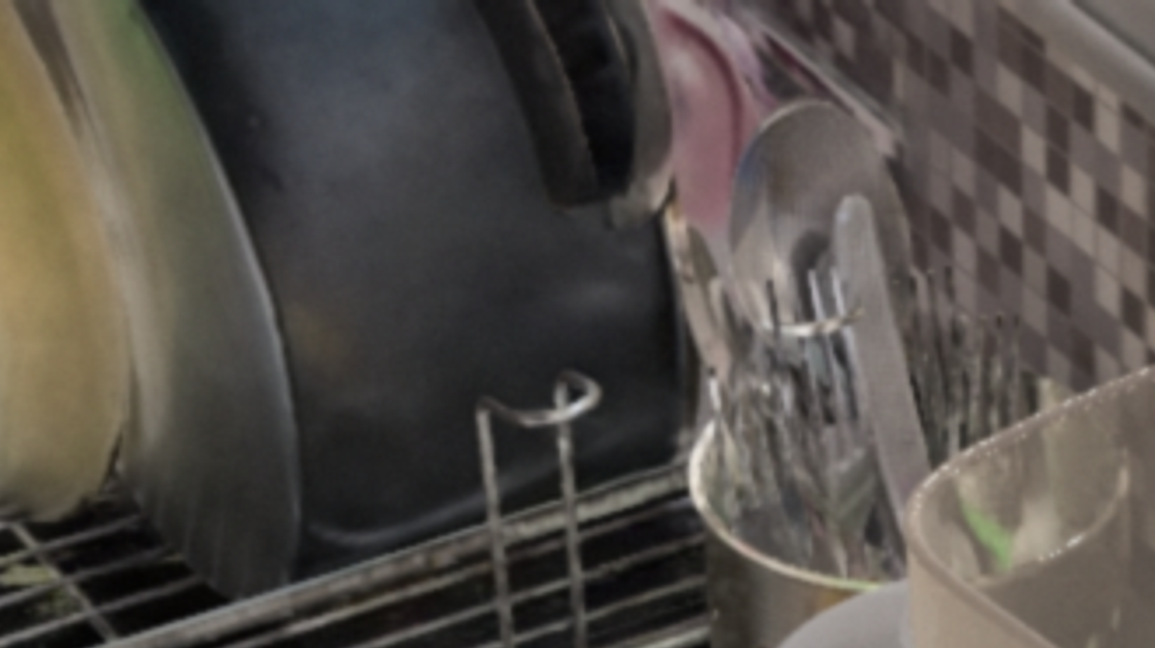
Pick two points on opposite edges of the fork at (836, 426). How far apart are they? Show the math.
Physical size: about 2.2 cm
Opposite edges: (787, 435), (871, 421)
Apparent size = sqrt((871 - 787)^2 + (435 - 421)^2) = 85 px
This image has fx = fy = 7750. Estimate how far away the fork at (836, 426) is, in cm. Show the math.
Distance = focal length * physical size / apparent size = 7750 * 2.2 / 85 = 200.6 cm
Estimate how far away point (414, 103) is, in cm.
197.5
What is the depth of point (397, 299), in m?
1.985
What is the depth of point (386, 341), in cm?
198.9
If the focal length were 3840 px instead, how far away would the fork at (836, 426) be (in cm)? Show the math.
Distance = focal length * physical size / apparent size = 3840 * 2.2 / 85 = 99.4 cm
